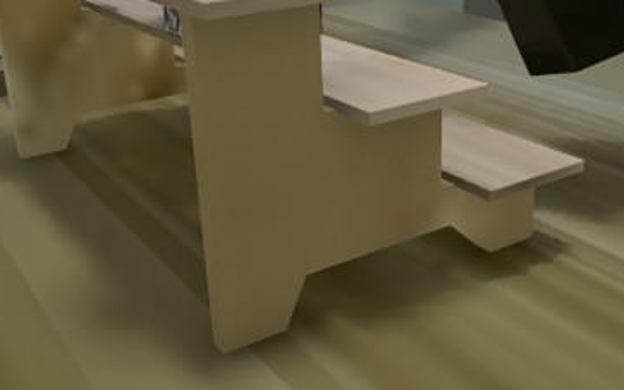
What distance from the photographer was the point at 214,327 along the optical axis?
0.305 m

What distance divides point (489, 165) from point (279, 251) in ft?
0.332

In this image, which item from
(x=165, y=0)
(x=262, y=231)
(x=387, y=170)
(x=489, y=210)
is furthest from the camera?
(x=489, y=210)

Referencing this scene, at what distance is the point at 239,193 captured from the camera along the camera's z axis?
0.936ft

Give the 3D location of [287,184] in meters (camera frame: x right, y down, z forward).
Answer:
(-0.008, -0.004, 0.295)

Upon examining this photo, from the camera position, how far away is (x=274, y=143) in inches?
11.27

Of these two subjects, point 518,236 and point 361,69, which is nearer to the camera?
point 361,69

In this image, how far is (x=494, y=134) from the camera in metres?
0.380

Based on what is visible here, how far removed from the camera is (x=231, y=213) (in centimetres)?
28.6

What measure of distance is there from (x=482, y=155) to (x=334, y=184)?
84 millimetres

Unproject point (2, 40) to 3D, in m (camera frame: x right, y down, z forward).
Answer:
(-0.173, -0.087, 0.477)

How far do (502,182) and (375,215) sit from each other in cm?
5.3

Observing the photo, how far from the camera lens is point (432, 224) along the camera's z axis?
0.339 metres

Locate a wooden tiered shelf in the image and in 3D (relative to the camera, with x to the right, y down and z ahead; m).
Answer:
(379, 172), at (0.025, -0.008, 0.315)

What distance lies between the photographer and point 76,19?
1.626 ft

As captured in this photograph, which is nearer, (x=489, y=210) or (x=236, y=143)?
(x=236, y=143)

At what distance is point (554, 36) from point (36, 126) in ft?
0.992

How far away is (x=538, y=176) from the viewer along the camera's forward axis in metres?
0.333
